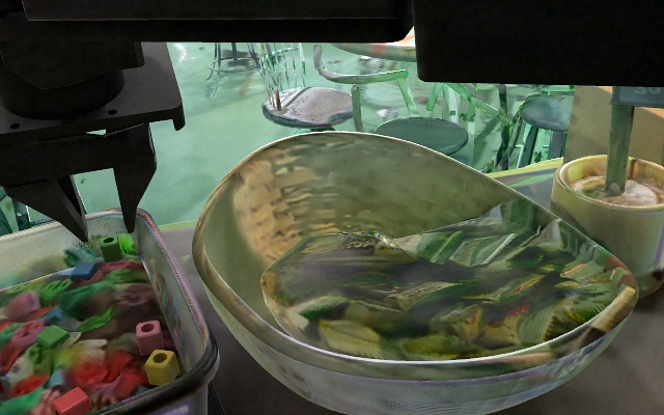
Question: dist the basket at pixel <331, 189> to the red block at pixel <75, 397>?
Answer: 22.8 centimeters.

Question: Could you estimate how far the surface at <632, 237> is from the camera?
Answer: 36.3 centimeters.

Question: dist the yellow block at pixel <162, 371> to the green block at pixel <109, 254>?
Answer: 11.7 centimeters.

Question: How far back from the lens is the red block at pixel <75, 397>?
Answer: 25.3 centimeters.

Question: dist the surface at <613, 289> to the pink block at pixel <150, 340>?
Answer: 21.5 centimeters.

